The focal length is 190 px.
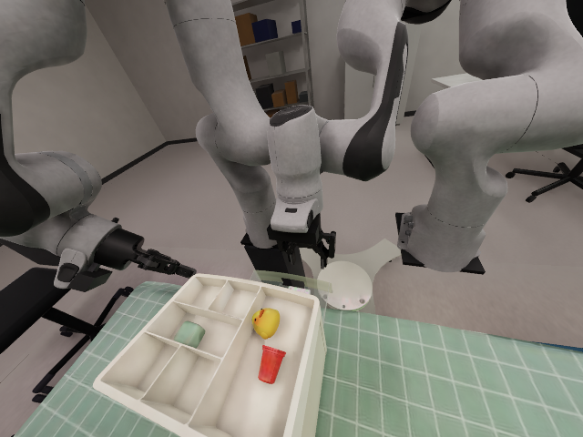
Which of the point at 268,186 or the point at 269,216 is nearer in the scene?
the point at 268,186

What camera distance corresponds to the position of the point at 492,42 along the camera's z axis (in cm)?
28.7

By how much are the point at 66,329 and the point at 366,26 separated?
2.11 metres

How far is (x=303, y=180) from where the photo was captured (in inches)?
12.40

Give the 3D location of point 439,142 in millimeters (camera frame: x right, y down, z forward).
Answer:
(237, -122, 305)

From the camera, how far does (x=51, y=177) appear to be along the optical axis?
27.2cm

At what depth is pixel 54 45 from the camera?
0.24m

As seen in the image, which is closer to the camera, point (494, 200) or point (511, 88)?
point (511, 88)

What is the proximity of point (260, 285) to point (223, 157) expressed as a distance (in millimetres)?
329

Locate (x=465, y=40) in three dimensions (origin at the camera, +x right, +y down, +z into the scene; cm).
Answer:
(28.8, -29.4, 31.4)

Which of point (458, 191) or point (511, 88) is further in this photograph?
point (458, 191)

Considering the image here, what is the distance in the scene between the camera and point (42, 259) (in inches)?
42.90

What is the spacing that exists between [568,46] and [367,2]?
10.94 inches

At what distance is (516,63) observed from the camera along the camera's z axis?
289 mm

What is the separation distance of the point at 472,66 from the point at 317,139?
304mm

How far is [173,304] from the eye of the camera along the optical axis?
277 mm

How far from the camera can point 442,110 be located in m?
0.28
